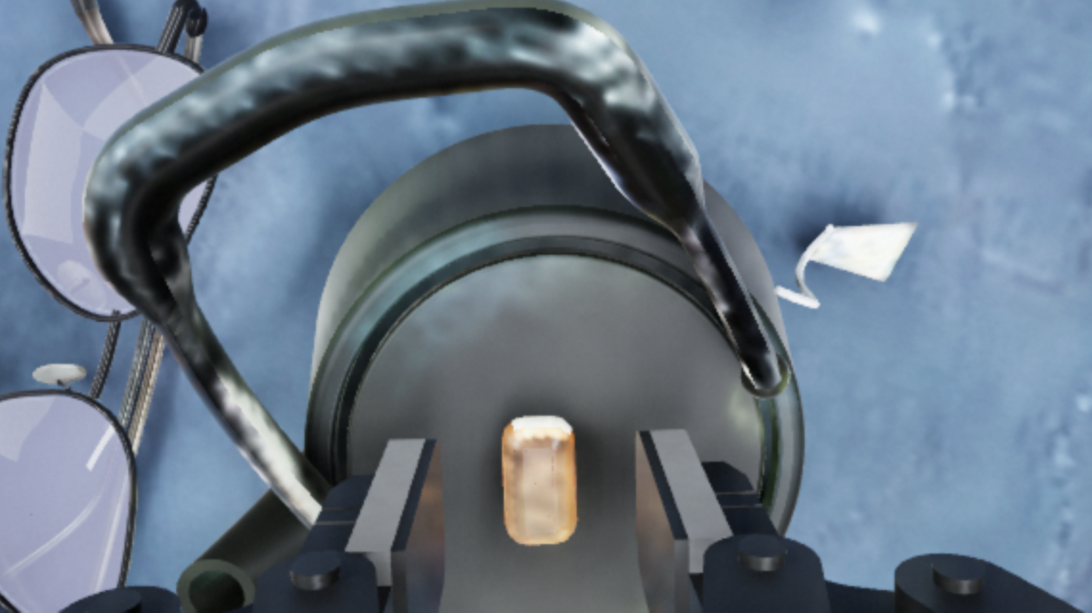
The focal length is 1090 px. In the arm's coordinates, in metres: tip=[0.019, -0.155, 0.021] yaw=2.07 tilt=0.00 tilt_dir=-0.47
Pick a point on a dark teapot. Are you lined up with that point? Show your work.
Dark teapot: at (610, 198)
Where the gripper would land: (539, 482)
Gap right in the image ≈ 0.012 m
Gap up in the image ≈ 0.040 m
Image right, in the arm's axes = (cos(yaw), sin(yaw)) = (cos(2.07), sin(2.07)) = (-0.479, 0.878)
Image up, in the arm's axes = (-sin(yaw), cos(yaw)) = (-0.878, -0.479)
Move = gap right * image right + gap up * image up = 0.012 * (-0.479, 0.878) + 0.040 * (-0.878, -0.479) = (-0.041, -0.009) m
Target = tip + move = (0.019, -0.155) + (-0.041, -0.009) = (-0.022, -0.164) m
Distance to move = sqrt((-0.041)^2 + (-0.009)^2) = 0.042 m
Lined up (within 0.02 m)? 0.042 >= 0.02, so no
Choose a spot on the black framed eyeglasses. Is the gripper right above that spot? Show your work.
Black framed eyeglasses: at (83, 489)
Where the gripper would land: (539, 482)
Gap right in the image ≈ -0.087 m
Gap up in the image ≈ -0.017 m
Image right, in the arm's axes = (cos(yaw), sin(yaw)) = (cos(2.07), sin(2.07)) = (-0.479, 0.878)
Image up, in the arm's axes = (-sin(yaw), cos(yaw)) = (-0.878, -0.479)
Move = gap right * image right + gap up * image up = -0.087 * (-0.479, 0.878) + (-0.017) * (-0.878, -0.479) = (0.057, -0.068) m
Target = tip + move = (0.019, -0.155) + (0.057, -0.068) = (0.076, -0.223) m
Distance to move = sqrt(0.057^2 + (-0.068)^2) = 0.089 m
Lined up (within 0.02 m)? 0.089 >= 0.02, so no
